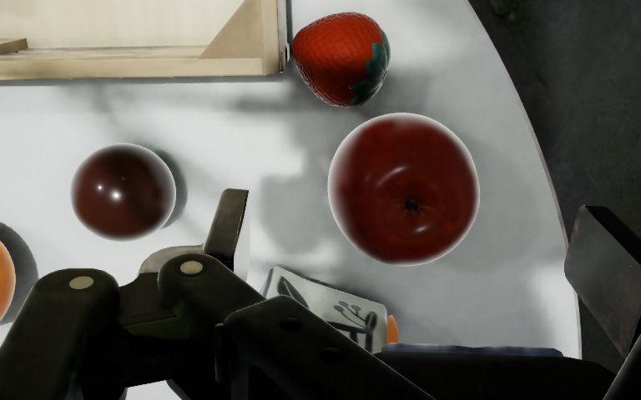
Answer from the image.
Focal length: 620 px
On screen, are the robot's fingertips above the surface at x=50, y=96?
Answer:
No.
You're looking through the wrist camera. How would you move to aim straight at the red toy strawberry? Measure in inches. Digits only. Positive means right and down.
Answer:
[-0.6, -0.4]
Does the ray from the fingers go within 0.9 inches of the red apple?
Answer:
No.
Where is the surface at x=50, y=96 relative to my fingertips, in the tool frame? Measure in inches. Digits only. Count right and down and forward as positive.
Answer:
[-6.6, 0.6, 6.9]
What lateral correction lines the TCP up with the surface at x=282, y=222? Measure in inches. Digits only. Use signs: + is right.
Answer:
-1.7
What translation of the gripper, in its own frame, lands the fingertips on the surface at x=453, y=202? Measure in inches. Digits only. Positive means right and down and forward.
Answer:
[1.5, 1.7, 3.7]
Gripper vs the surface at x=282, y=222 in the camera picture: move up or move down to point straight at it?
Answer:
down
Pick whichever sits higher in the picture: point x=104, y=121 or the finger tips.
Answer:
Point x=104, y=121.
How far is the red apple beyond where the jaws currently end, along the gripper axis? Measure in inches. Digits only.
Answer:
3.7
